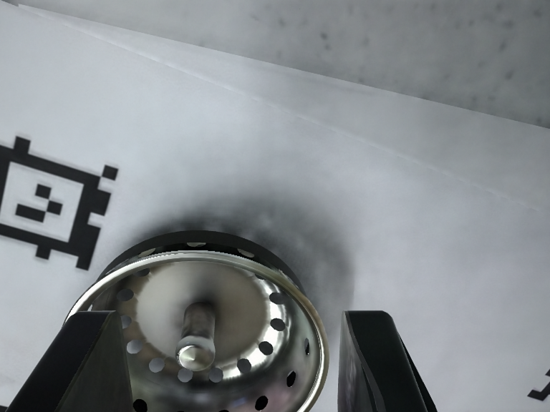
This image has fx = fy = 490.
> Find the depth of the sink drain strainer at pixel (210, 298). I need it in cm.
Estimated at 16.9 centimeters.
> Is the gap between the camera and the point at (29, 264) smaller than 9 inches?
yep
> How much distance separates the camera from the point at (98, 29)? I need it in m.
I'd estimate 0.134 meters.
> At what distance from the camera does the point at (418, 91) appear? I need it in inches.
5.9 inches, roughly.
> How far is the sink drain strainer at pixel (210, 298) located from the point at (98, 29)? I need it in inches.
It comes to 3.6 inches.
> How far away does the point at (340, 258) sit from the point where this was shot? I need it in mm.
Close to 170 millimeters.
